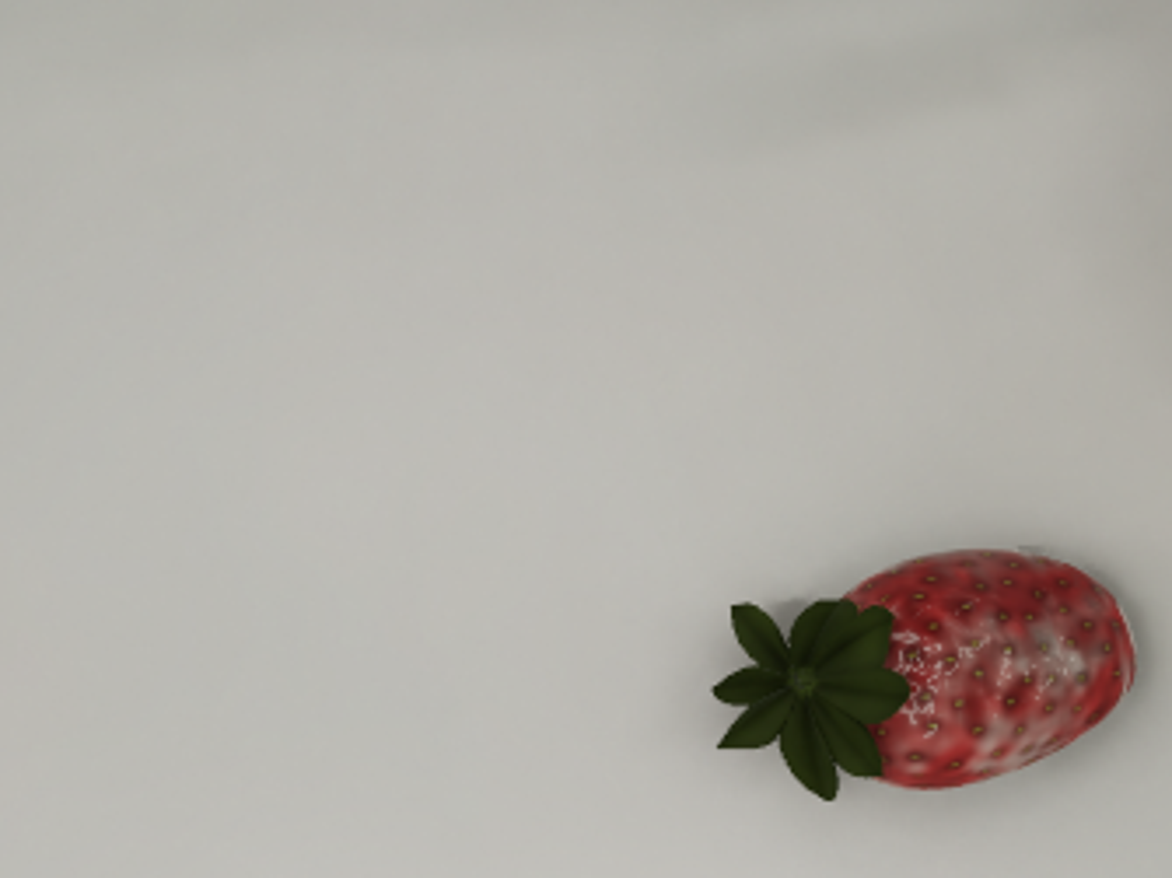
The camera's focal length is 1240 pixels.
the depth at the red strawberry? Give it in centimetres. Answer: 22.3 cm
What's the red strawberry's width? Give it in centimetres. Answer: 4.1 cm
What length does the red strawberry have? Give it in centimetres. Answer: 7.3 cm
